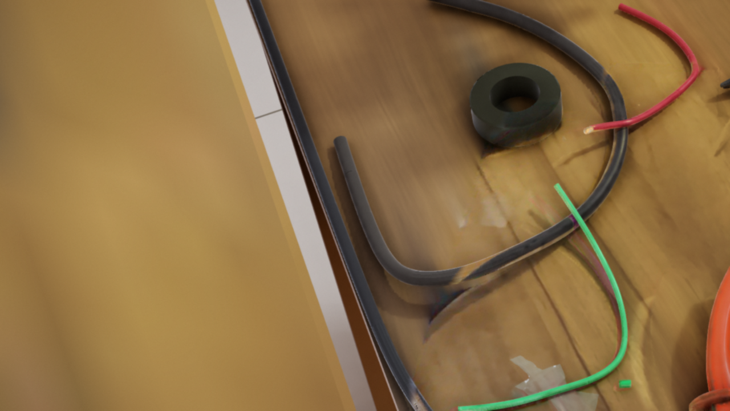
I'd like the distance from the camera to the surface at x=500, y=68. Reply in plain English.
It's roughly 984 mm from the lens.

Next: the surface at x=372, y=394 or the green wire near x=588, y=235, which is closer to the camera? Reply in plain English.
Looks like the green wire near x=588, y=235.

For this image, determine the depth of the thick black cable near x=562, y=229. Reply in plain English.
Looks like 892 mm.

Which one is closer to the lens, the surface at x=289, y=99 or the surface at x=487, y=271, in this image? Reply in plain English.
The surface at x=487, y=271.

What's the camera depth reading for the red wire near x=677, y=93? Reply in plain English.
Roughly 962 mm from the viewpoint.

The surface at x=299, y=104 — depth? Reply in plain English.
I'd estimate 1014 mm.

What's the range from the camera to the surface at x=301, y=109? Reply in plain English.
Looks like 1011 mm.

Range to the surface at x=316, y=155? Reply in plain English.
Approximately 979 mm.

